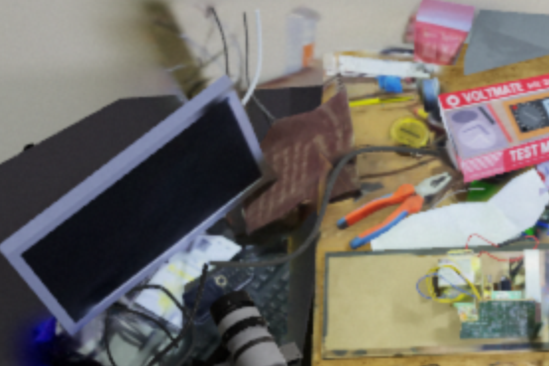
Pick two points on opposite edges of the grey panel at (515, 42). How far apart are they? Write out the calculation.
Physical size: about 8.3 cm
Opposite edges: (515, 11), (515, 62)
Size in the image = 62 - 11 = 51 px
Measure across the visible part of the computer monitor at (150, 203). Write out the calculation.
Physical size: about 41.6 cm
Opposite edges: (34, 292), (251, 128)
Size in the image = sqrt((251 - 34)^2 + (292 - 128)^2) = 272 px
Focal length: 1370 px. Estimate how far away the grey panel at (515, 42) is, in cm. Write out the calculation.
Depth = focal length * physical size / size in the image = 1370 * 8.3 / 51 = 223.0 cm
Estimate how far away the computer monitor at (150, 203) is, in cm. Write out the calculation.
Depth = focal length * physical size / size in the image = 1370 * 41.6 / 272 = 209.5 cm
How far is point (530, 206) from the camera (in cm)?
218.1
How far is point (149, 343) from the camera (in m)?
2.263
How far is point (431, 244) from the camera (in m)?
2.181
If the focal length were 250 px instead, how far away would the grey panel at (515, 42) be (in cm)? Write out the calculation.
Depth = focal length * physical size / size in the image = 250 * 8.3 / 51 = 40.7 cm
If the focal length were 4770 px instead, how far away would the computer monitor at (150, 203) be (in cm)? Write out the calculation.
Depth = focal length * physical size / size in the image = 4770 * 41.6 / 272 = 729.5 cm
